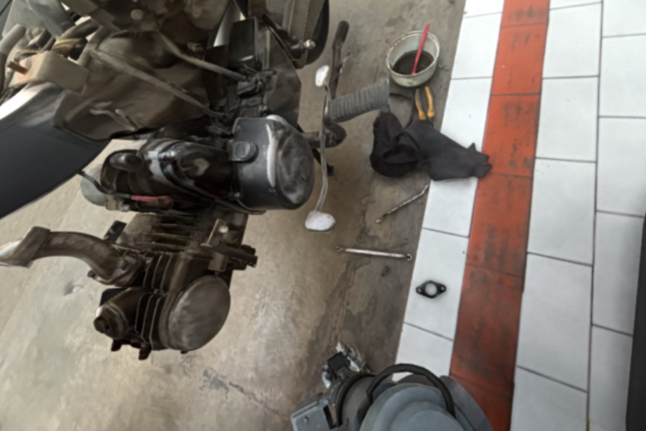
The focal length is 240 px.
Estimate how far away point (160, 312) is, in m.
0.261
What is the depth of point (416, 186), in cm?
62.1
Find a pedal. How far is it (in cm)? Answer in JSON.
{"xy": [318, 219], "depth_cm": 34.4}
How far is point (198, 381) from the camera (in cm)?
64.8
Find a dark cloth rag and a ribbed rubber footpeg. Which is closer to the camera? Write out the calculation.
Dark cloth rag: at (448, 160), depth ≈ 55.3 cm
Ribbed rubber footpeg: at (346, 106), depth ≈ 34.0 cm
Depths: 34.0 < 55.3
Closer to the camera: ribbed rubber footpeg
